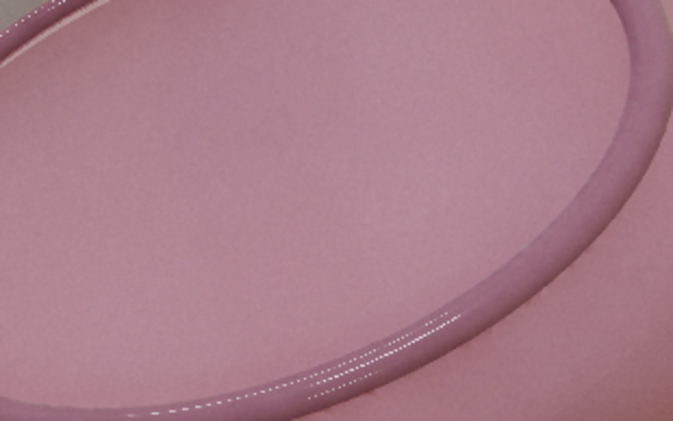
Measure the surface at 113,376 to the surface at 643,74, straight line.
about 3.2 inches
Tell me if the surface at 5,348 is farther away than the surface at 294,85.
no
how far away is the surface at 396,374 from the camera in this shot
about 6.9 inches
